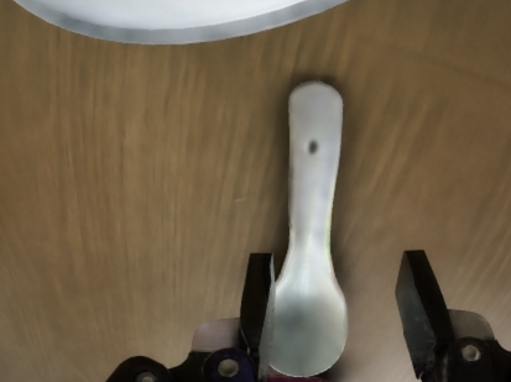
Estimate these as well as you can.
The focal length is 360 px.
Could you tell me the side and height adjustment to line the gripper up with the white spoon located at (303, 345)?
1.1 cm to the left, then 7.4 cm down
Determine the left-right offset of pixel (353, 124) from the fingertips.
0.7 cm to the right
What distance lies between pixel (243, 214) and the tips of the gripper?
4.9 cm
In the end effector frame, what up/down move lines me up with pixel (353, 124)?
3.9 cm up
